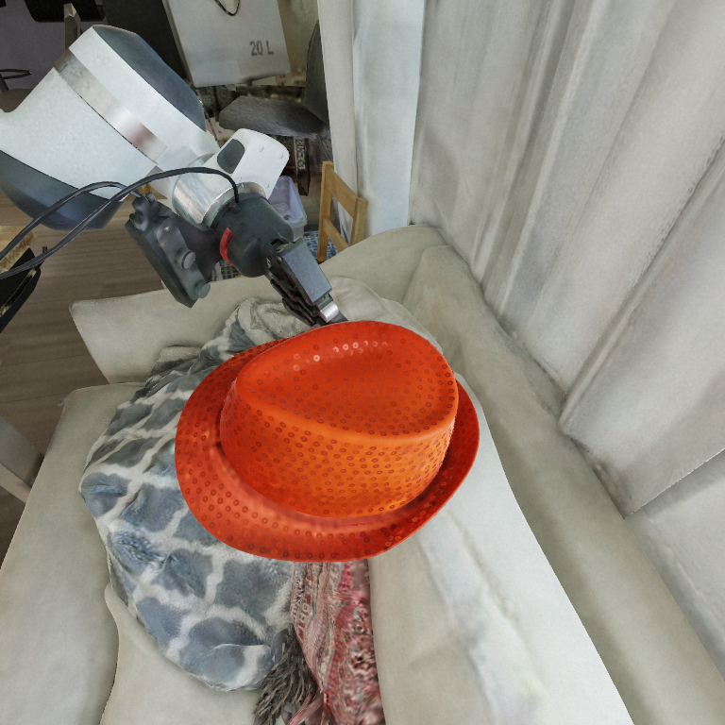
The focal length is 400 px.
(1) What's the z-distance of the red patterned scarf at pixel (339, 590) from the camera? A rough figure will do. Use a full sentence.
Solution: Seen from the camera, the red patterned scarf at pixel (339, 590) lies at a depth of 49 cm.
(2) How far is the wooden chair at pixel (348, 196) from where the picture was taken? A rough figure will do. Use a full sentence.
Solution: The depth at the wooden chair at pixel (348, 196) is 116 cm.
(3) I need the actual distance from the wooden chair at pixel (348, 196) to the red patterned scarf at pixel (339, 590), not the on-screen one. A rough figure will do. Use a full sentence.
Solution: As the crow flies, the wooden chair at pixel (348, 196) to the red patterned scarf at pixel (339, 590) is 101 cm.
